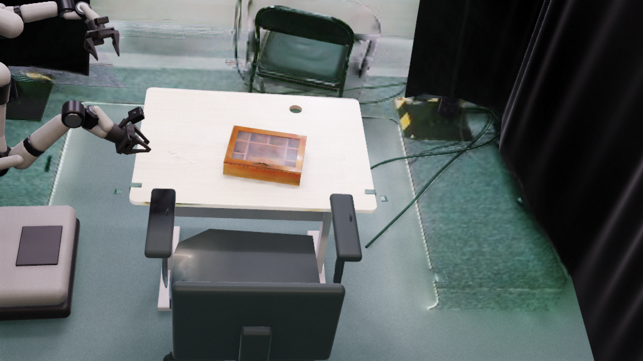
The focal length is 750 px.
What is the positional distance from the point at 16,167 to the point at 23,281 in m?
0.70

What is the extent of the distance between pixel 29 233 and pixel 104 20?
89.7 cm

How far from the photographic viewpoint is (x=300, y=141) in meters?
2.59

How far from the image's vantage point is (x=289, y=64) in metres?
3.43

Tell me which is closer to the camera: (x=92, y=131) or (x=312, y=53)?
(x=92, y=131)

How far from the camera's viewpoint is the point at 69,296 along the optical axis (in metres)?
2.84

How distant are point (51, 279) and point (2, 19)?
3.151 feet

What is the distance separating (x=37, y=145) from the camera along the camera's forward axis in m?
2.18

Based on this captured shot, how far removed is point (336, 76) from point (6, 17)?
4.856ft

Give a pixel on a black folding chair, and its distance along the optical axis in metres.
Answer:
(300,37), 3.593 metres

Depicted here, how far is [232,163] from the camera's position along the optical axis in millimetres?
2468

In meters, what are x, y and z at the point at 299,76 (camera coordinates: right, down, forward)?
(-0.098, -0.470, 3.399)

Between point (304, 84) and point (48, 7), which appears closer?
point (48, 7)

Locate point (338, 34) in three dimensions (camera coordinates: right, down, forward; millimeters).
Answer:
(71, -622, 3205)

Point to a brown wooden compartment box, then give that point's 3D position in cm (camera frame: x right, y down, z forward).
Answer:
(258, 153), at (-21.2, -9.2, 252.2)

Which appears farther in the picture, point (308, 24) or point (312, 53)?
point (312, 53)

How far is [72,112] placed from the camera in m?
2.14

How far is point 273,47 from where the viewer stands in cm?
350.7

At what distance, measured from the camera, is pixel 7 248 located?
9.348 feet
